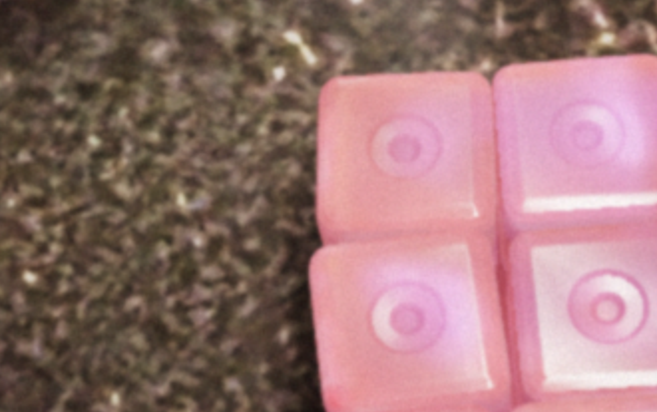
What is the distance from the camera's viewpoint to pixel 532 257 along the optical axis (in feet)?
1.766

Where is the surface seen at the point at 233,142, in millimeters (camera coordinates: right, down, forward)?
(-37, -25, 685)

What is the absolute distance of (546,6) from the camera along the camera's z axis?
2.283 ft

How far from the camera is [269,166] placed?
2.229 feet

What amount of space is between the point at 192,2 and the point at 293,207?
0.333 ft

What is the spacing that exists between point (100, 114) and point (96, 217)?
45 millimetres

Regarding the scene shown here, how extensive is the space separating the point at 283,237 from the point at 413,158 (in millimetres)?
119

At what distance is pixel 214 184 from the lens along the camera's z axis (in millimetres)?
678

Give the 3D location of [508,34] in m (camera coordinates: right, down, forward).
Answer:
(0.069, -0.066, 0.693)

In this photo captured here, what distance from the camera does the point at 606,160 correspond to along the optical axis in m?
0.551

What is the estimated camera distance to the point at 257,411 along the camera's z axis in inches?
25.18

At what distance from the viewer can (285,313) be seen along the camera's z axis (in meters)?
0.654

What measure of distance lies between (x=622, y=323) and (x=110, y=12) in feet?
0.915

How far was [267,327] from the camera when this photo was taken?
65.2cm

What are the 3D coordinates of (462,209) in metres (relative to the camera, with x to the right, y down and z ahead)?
(0.041, 0.001, 0.547)

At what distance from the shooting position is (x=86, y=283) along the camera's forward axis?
2.187 feet
